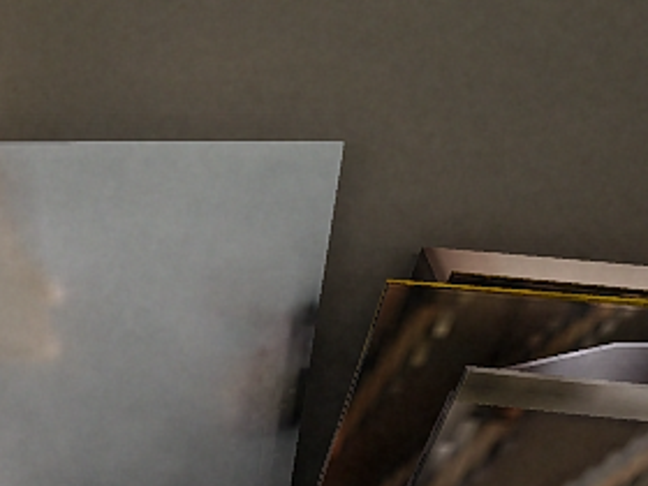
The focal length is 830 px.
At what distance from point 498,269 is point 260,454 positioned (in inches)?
1.49

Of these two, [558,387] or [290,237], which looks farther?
[290,237]

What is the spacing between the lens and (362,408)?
77mm

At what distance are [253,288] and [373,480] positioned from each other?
0.90 inches

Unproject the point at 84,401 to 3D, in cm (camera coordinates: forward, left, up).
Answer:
(9.5, 2.8, -1.9)

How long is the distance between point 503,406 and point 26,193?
0.05 meters

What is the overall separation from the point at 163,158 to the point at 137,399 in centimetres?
3.2

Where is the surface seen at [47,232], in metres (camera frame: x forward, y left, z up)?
(0.081, 0.028, 0.001)

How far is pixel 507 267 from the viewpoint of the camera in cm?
9.2

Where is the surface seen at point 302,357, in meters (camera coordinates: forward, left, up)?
(0.096, 0.003, -0.013)

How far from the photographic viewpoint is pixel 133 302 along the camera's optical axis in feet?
0.28

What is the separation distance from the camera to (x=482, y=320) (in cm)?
7.3

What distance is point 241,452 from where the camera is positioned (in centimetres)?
10.4

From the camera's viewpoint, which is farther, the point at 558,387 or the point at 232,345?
the point at 232,345

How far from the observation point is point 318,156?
81mm

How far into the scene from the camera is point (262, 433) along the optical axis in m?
0.10

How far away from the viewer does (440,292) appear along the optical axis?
0.07 m

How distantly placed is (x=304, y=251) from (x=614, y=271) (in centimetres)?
3.3

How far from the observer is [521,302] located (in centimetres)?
7.2
